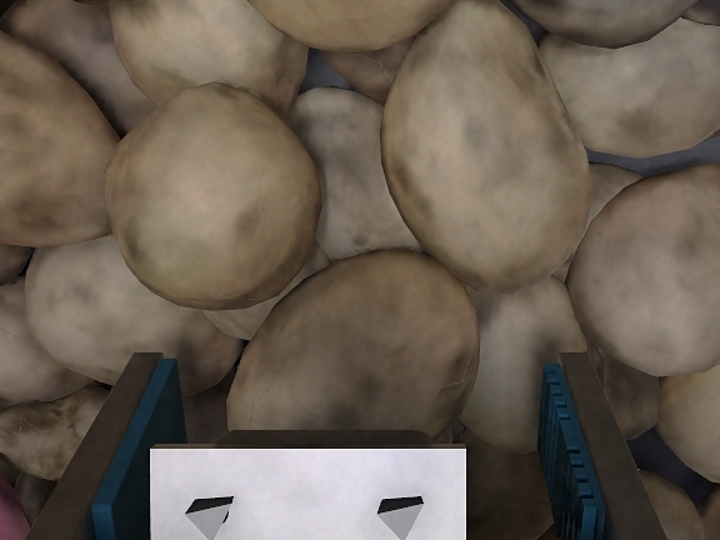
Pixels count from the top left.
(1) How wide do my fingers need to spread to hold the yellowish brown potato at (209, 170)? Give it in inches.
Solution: 1.7
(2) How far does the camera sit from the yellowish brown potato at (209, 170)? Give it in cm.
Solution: 16.5
